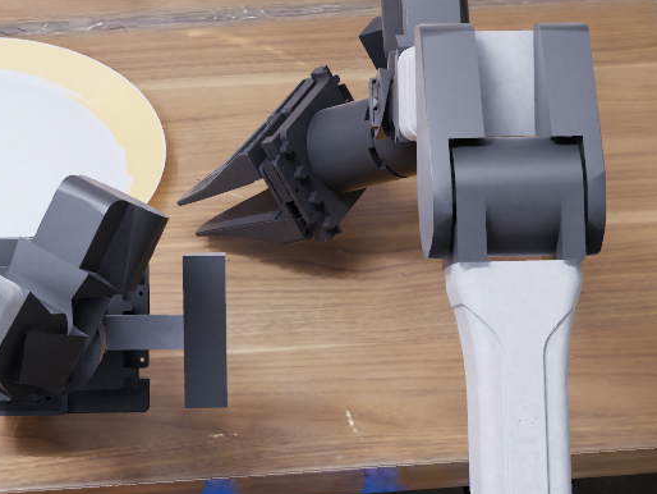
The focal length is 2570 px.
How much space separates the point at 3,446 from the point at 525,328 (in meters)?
0.426

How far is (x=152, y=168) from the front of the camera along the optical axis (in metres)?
1.784

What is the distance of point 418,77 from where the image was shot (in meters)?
1.351

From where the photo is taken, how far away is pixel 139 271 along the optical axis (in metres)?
1.456

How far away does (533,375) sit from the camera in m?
1.307

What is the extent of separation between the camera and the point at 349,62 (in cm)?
190.8

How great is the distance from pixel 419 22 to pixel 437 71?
11.69 inches

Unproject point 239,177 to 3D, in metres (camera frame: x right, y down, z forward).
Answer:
(-0.058, -0.046, 1.685)

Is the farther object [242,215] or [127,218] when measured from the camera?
[242,215]

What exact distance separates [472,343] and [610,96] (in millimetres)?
613

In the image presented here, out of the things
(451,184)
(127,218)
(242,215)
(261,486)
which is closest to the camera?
(451,184)

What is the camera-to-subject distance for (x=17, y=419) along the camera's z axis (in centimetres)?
161.5

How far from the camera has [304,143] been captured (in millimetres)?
1680

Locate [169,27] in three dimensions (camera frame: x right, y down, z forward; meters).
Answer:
(-0.120, -0.165, 1.931)

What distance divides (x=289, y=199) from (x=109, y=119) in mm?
215

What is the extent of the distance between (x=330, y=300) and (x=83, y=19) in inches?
13.98

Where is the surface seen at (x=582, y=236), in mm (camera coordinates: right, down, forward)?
(129, -6, 1311)

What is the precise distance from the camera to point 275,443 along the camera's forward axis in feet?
5.279

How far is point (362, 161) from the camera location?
165.9cm

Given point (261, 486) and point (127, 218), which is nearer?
point (127, 218)

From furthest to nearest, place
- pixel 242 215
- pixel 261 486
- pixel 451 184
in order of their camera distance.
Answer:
pixel 242 215 → pixel 261 486 → pixel 451 184

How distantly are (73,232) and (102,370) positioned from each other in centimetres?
15.0
